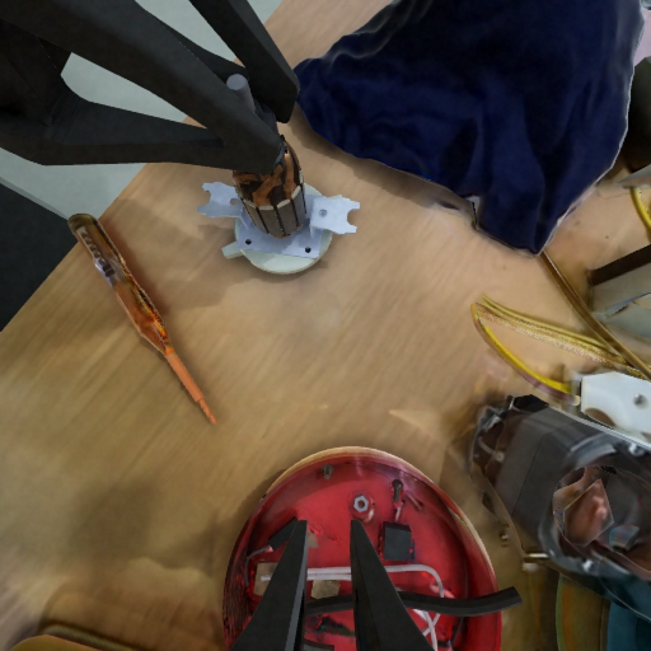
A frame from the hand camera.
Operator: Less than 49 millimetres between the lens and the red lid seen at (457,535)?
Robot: No
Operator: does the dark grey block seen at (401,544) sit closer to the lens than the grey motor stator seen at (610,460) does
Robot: No
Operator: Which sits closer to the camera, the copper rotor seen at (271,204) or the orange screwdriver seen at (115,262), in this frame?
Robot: In the depth comparison of the copper rotor seen at (271,204) and the orange screwdriver seen at (115,262), the closer one is the copper rotor.
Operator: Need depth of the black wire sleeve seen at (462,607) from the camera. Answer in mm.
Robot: The camera is separated from the black wire sleeve seen at (462,607) by 98 millimetres.
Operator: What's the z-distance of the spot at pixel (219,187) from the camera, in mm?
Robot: Relative to the camera, the spot at pixel (219,187) sits at a depth of 127 millimetres.
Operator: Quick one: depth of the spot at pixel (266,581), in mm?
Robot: The spot at pixel (266,581) lies at roughly 116 millimetres from the camera.
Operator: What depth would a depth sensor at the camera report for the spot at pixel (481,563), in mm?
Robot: The z-distance from the camera to the spot at pixel (481,563) is 106 millimetres.
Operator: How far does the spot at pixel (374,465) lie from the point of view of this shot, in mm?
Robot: The spot at pixel (374,465) is at a depth of 124 millimetres.
